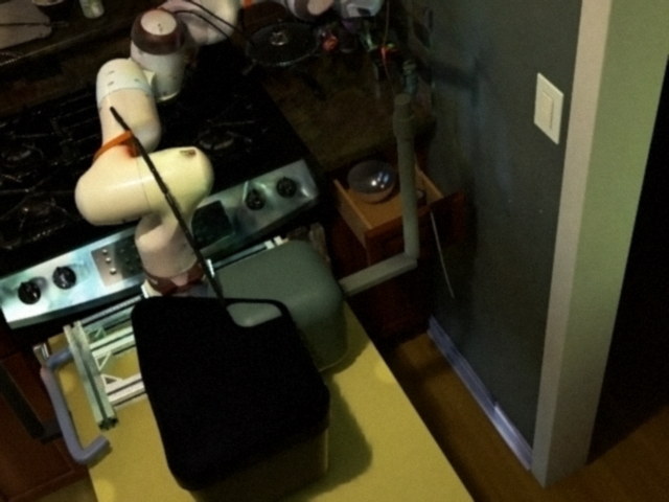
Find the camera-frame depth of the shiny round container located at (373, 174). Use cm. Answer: 228
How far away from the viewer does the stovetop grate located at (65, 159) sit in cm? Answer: 215
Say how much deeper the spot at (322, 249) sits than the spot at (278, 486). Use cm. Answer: 43
